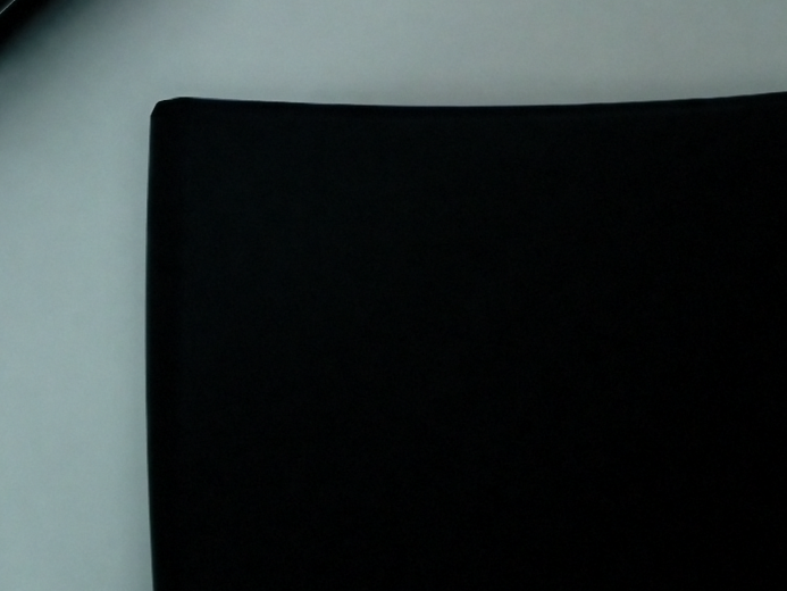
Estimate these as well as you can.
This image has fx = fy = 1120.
Figure out whether pixel (42, 321) lies left or right of the hand.
A. right
B. left
B
Would you say pixel (334, 296) is left or right of the gripper?
A. right
B. left
B
Tell me how much farther the gripper must advance to line up with pixel (528, 101).
A. 5 cm
B. 8 cm
C. 3 cm
A
hand lined up w/ pixel (528, 101) to within 1 cm?
A. No
B. Yes
A
Is the gripper going to be short of pixel (42, 321) even after moving 2 cm in the direction it points?
A. No
B. Yes
B
